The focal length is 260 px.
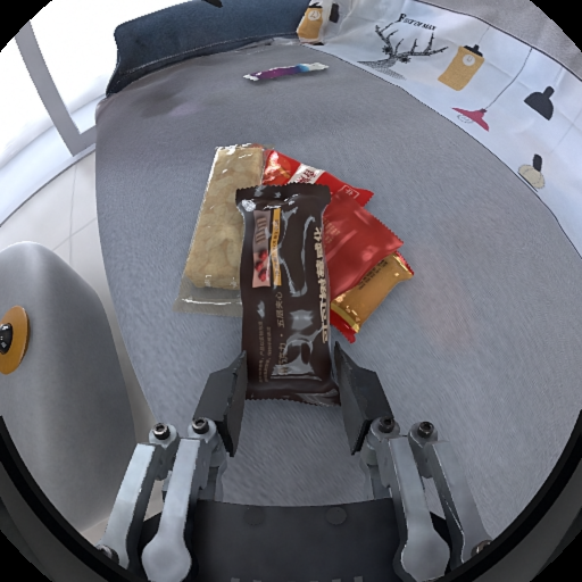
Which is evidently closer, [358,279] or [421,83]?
[358,279]

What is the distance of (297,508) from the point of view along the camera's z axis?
0.047m

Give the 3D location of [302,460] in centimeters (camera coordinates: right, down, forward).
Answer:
(0.6, 9.2, 12.0)

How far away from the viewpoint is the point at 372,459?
2.82 inches

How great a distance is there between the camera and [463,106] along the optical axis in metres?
0.306

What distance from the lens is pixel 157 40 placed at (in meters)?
0.311

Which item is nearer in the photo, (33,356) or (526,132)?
(33,356)

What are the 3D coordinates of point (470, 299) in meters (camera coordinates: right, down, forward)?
(0.131, 0.006, 0.158)

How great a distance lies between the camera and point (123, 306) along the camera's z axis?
0.166m

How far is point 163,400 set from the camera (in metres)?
0.138

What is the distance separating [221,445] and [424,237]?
0.629 ft

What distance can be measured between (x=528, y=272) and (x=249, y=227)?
24.5cm

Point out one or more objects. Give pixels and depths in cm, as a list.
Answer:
- dark wrapped snack bar [300,294]: 12.2 cm

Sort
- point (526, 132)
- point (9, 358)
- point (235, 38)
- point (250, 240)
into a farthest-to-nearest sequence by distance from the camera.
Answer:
point (235, 38)
point (526, 132)
point (9, 358)
point (250, 240)

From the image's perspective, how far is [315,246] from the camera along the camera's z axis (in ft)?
0.411

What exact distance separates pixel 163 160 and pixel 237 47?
497mm

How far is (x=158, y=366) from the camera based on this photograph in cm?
14.5

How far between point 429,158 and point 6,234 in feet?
5.245
